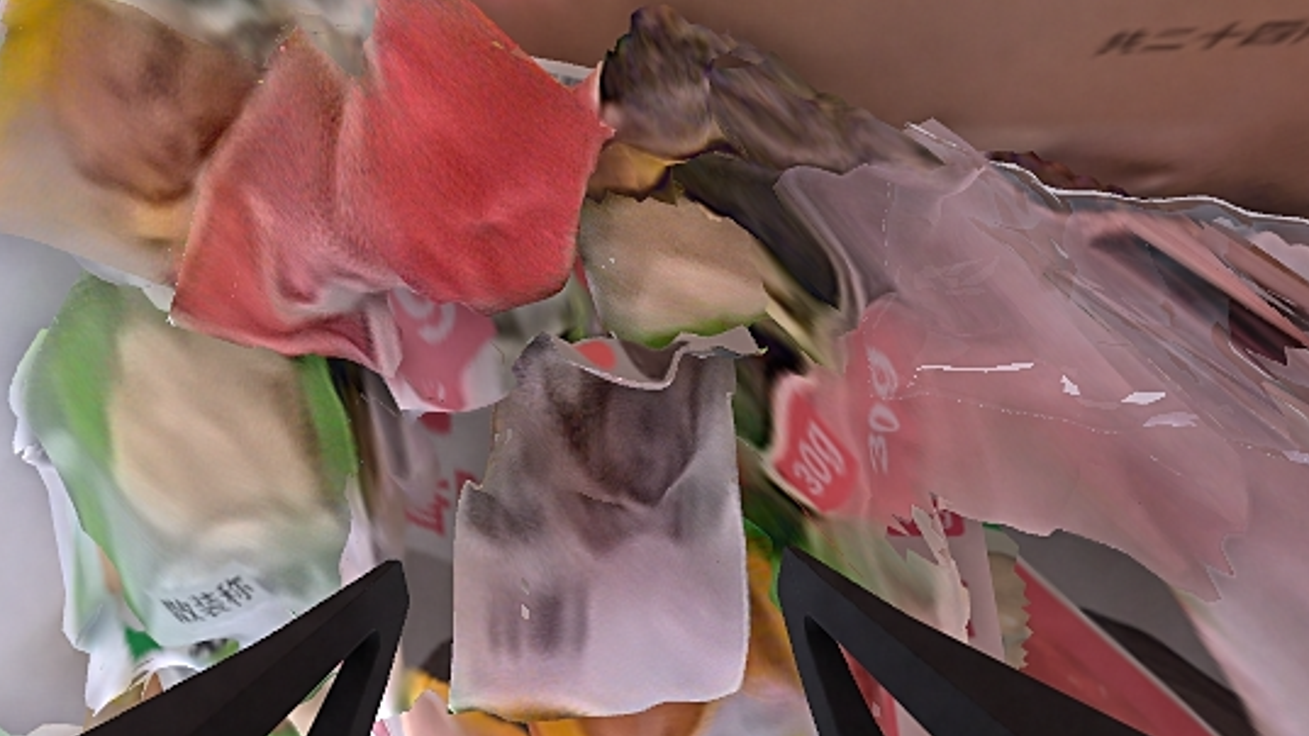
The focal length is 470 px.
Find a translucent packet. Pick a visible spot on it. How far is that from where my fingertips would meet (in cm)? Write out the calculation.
Where the fingertips would meet: pixel (593, 579), depth ≈ 11.1 cm
Translucent packet: pixel (542, 600), depth ≈ 11.6 cm
Ahead = object depth - fingertip depth = 11.6 - 11.1 = 0.5 cm
Right of the fingertips ≈ -1.3 cm
Down from the fingertips ≈ 0.9 cm
Distance = √(ahead² + right² + down²) = √(0.5² + (-1.3)² + 0.9²) = 1.7 cm
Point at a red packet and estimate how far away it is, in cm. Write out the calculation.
Pixel: (427, 166)
Edges: (369, 241), (534, 63)
Size in the image = √((534 - 369)² + (241 - 63)²) = 243 px
Real size ≈ 6.8 cm
Depth = focal length × real size / size in the image = 470 × 6.8 / 243 = 13.2 cm
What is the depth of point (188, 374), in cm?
13.7
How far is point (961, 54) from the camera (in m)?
0.134
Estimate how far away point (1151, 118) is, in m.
0.138
